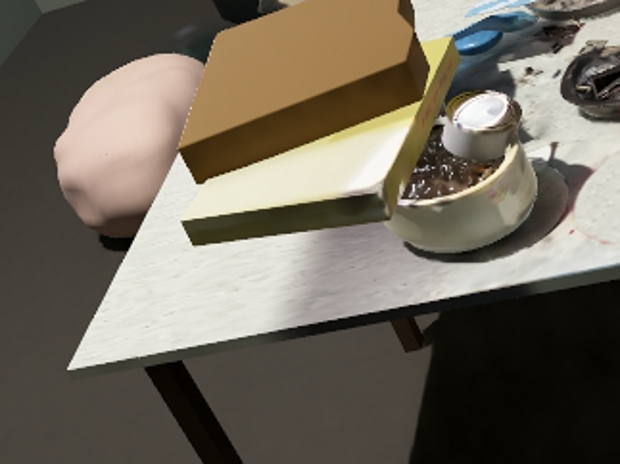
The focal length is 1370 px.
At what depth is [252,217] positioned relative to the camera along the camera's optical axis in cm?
169.0

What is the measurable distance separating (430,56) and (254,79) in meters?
0.25

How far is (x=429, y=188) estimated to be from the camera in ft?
5.55

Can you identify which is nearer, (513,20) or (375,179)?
(375,179)

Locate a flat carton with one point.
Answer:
[248, 98]

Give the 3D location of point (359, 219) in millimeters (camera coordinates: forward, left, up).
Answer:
(1641, -60, 15)

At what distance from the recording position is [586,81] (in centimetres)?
185.2

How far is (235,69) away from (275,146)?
0.602ft

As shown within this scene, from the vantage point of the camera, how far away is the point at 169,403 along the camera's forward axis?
1.95 metres

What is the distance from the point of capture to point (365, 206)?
5.334 ft

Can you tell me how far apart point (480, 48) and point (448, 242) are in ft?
1.69

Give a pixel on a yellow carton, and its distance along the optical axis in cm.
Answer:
(365, 181), 164.0 cm

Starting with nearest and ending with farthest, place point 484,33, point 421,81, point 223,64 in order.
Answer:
point 421,81 < point 223,64 < point 484,33

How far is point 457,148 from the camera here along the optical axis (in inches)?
66.68

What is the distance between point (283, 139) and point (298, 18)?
10.72 inches

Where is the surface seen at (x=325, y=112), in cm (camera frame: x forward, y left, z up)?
(175.0, -2.0, 15.4)

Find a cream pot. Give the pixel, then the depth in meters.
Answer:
(488,215), 1.644 meters

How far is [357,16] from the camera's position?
1.89 meters

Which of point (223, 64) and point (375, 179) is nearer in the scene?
point (375, 179)

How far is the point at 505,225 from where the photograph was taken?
1658 mm
